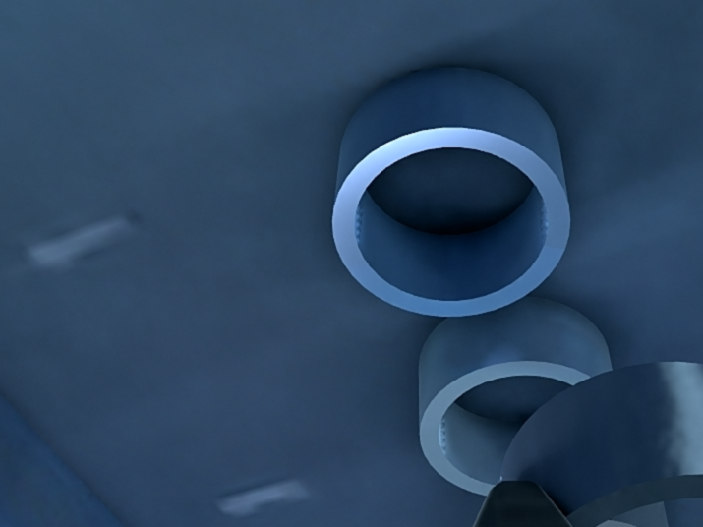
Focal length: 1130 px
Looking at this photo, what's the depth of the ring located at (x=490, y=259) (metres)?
Looks like 0.121 metres.
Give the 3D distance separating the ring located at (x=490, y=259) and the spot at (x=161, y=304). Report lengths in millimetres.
41 millimetres
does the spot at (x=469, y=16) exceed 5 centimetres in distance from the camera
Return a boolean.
true
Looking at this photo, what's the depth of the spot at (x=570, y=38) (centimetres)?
About 11.1 centimetres from the camera.
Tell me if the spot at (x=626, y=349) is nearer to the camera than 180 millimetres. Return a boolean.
true
